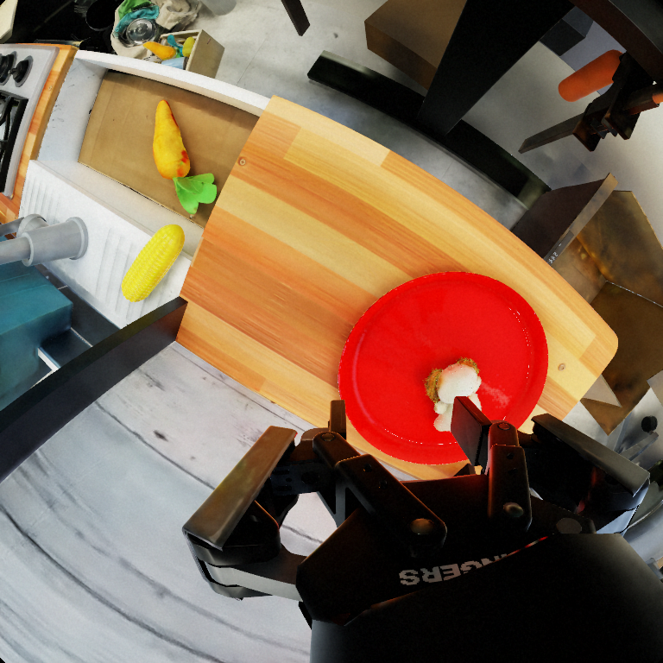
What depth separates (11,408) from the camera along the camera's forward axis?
0.11 metres

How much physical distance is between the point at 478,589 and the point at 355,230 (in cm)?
23.4

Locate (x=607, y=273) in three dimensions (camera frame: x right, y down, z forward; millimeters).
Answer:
(771, -163, 653)

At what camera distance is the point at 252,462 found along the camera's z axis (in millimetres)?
93

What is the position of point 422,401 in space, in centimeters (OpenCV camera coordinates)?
(8.2, 6.3, 27.5)

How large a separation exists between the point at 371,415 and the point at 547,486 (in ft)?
0.64

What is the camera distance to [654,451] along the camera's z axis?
0.88 metres

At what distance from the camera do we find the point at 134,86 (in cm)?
27.9

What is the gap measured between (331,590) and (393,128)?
0.84 meters

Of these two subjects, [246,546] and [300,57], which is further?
[300,57]

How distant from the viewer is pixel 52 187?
0.842 ft

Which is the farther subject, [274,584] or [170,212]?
[170,212]

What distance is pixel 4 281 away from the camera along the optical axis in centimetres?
19.4

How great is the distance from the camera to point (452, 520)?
0.233 ft

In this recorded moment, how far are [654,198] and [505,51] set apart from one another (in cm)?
90.0

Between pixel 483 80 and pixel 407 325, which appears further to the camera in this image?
pixel 483 80

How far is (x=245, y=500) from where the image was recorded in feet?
0.25
